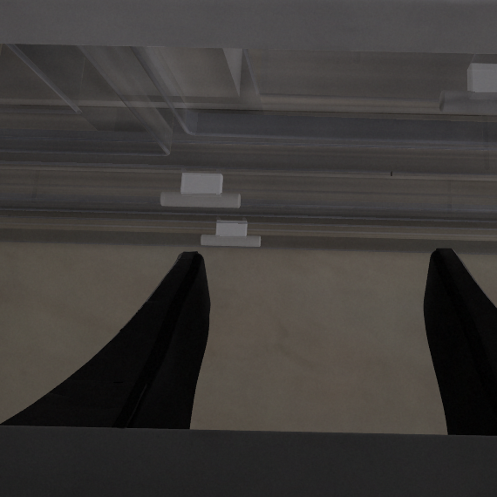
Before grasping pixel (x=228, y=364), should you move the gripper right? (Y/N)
N
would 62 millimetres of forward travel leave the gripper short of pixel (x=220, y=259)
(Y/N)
Y
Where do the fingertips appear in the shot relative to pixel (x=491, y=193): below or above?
below
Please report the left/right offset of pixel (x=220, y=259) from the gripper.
53 millimetres to the left
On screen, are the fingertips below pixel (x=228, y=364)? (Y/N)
N
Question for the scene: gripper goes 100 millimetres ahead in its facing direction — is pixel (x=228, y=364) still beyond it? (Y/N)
N
